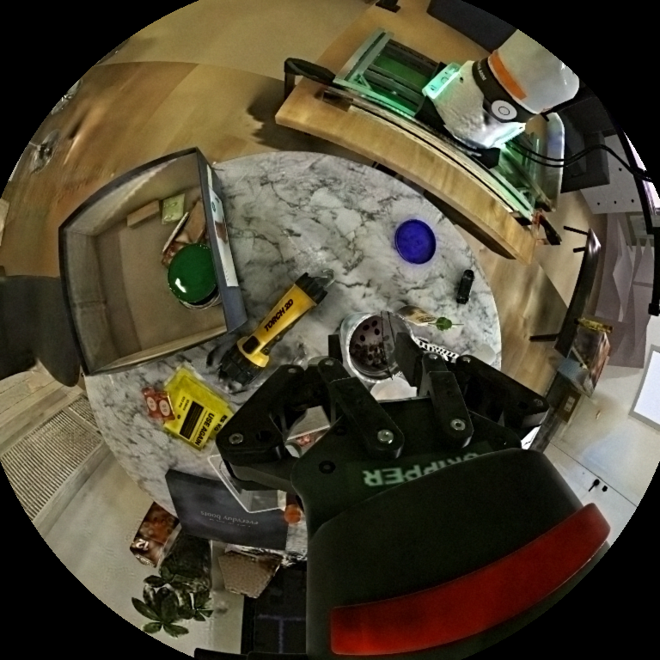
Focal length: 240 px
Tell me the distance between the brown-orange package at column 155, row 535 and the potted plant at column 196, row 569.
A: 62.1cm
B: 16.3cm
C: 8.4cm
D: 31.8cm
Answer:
B: 16.3cm
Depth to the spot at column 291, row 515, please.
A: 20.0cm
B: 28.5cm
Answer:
B: 28.5cm
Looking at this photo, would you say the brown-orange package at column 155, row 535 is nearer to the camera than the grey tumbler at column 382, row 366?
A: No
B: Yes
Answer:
A: No
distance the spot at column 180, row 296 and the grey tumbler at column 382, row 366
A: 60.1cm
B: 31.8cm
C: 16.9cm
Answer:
B: 31.8cm
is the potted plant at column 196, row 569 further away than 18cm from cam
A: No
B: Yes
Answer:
B: Yes
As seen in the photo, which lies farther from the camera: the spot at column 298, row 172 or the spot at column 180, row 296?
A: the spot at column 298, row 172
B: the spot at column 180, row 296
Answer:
A: the spot at column 298, row 172
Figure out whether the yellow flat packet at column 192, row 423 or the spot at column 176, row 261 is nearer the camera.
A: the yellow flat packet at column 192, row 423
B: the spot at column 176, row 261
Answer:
B: the spot at column 176, row 261
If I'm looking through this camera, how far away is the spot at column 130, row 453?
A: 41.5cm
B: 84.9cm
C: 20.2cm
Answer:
A: 41.5cm
